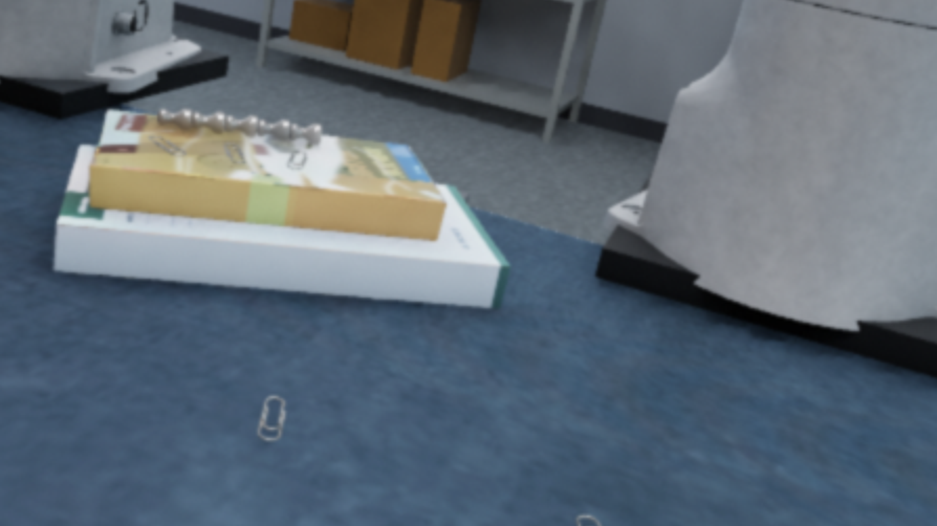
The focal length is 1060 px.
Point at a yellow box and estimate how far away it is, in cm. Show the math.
Location: (258, 193)
Opposite edges: (92, 158), (439, 191)
Span in pixels = sqrt((439 - 92)^2 + (191 - 158)^2) = 349 px
Real span ≈ 15.6 cm
Distance from the camera = focal length * real span / span in pixels = 1060 * 15.6 / 349 = 47.4 cm
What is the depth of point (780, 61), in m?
0.489
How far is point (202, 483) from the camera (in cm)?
31.9
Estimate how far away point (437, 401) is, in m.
0.391
